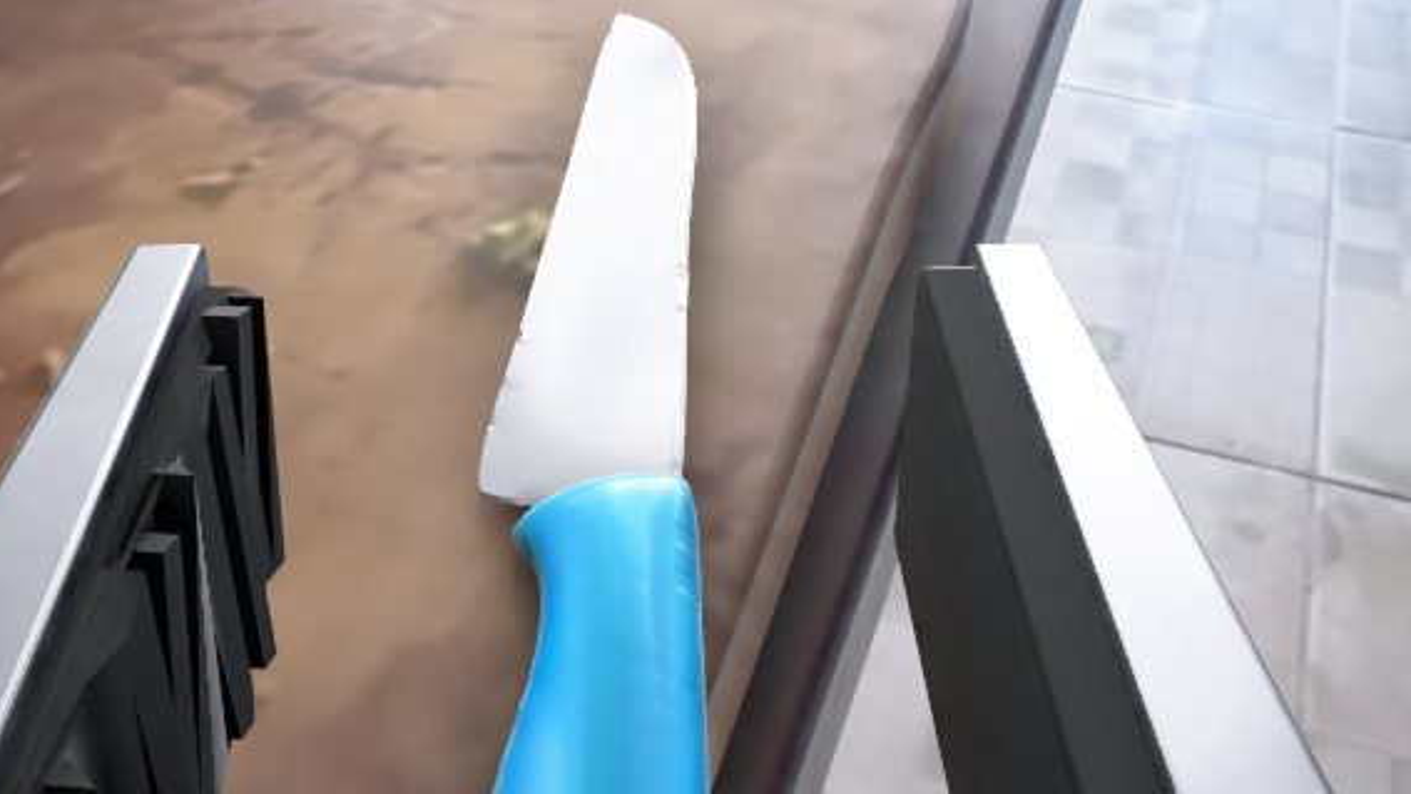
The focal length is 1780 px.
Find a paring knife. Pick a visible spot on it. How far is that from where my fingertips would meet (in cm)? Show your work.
Where the fingertips would meet: pixel (589, 404), depth ≈ 10.1 cm
Paring knife: pixel (613, 700), depth ≈ 16.4 cm
Forward = object depth − fingertip depth = 16.4 − 10.1 = 6.3 cm
Right of the fingertips ≈ 0.1 cm
Down from the fingertips ≈ 3.5 cm
Distance = √(forward² + right² + down²) = √(6.3² + 0.1² + 3.5²) = 7.2 cm
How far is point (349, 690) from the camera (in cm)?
17.7
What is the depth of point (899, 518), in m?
0.103
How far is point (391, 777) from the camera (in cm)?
17.0
